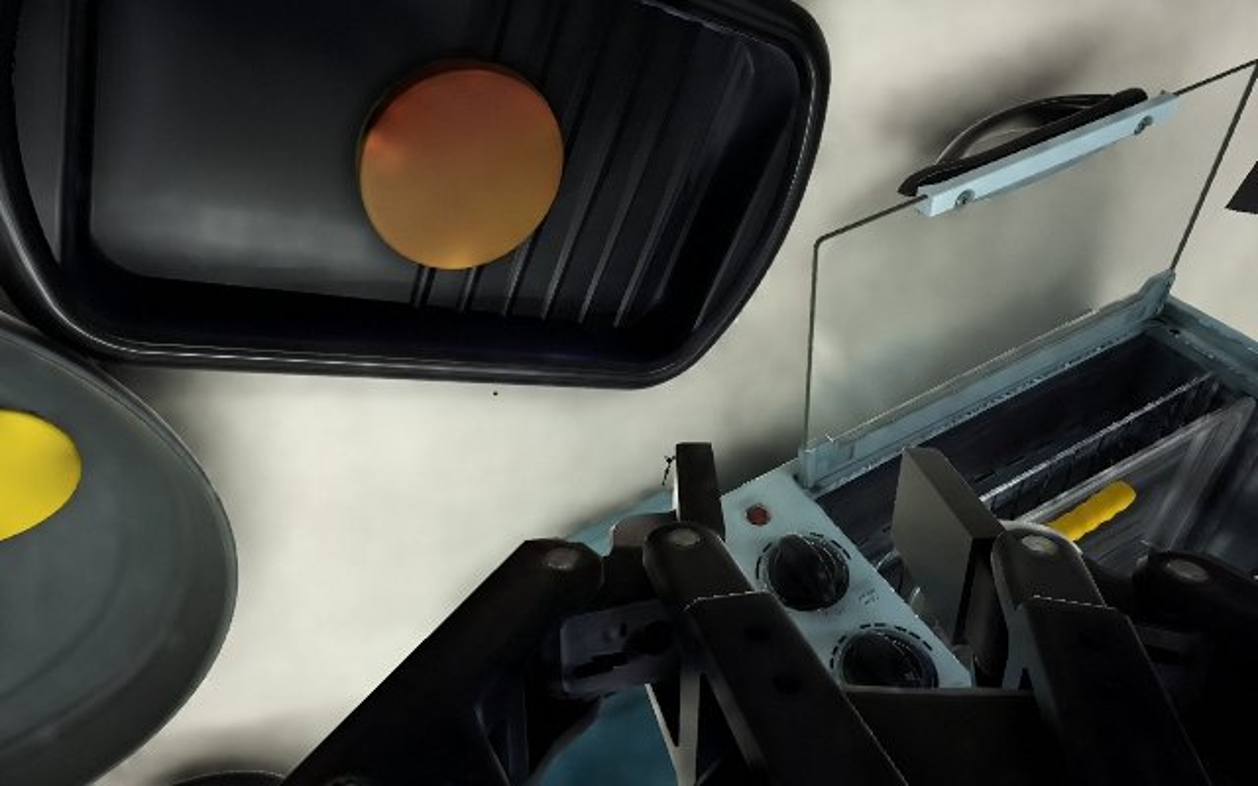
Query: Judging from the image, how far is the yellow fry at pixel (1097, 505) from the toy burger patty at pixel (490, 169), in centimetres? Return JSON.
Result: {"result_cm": 35.0}
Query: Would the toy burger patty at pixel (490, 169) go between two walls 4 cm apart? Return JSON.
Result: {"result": false}
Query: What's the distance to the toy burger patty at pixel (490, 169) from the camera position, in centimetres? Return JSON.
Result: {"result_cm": 26.8}
